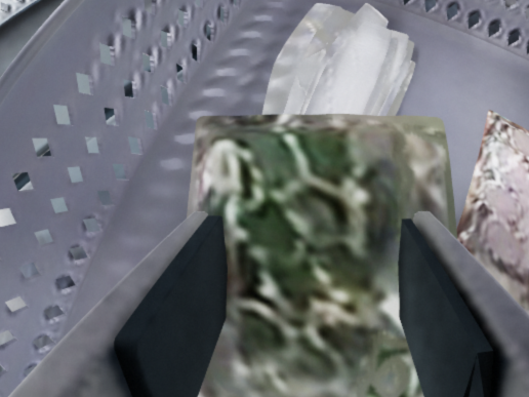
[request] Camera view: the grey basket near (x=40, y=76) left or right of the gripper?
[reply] left
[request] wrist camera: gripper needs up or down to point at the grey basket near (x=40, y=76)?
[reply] up
